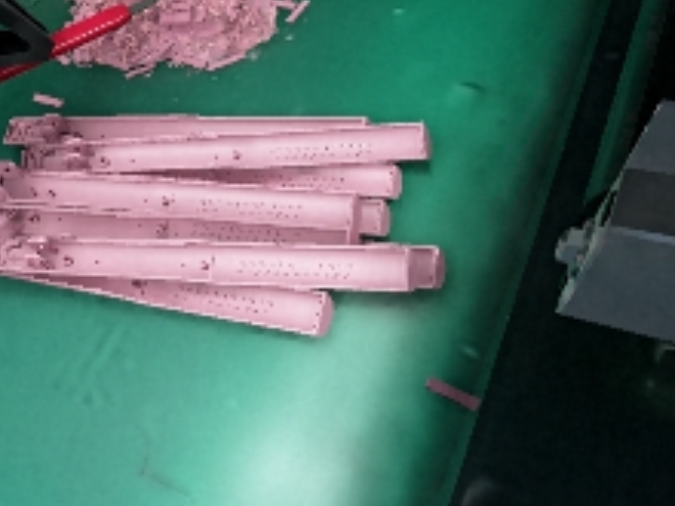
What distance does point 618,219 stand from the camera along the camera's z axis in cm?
28.2

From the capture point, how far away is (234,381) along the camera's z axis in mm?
364

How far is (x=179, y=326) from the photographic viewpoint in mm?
385

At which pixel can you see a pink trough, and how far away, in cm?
(127, 188), 41.8 cm

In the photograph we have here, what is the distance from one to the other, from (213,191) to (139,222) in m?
0.055

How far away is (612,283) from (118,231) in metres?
0.294

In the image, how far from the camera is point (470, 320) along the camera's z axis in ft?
1.254

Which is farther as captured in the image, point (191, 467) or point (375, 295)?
point (375, 295)

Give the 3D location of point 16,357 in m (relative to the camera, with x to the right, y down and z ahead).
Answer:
(-0.217, 0.070, 0.376)

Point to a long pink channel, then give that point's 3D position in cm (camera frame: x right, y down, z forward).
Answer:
(323, 148), at (-1.4, -7.1, 44.3)

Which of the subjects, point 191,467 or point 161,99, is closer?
point 191,467

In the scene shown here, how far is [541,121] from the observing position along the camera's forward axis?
0.460 metres

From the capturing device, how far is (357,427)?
348 mm

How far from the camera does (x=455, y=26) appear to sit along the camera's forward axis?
0.514 meters

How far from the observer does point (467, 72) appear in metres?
0.488

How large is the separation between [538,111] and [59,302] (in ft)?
1.163

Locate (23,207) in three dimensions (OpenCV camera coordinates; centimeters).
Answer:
(-22.0, -3.2, 39.8)

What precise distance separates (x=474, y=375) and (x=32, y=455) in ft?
0.882
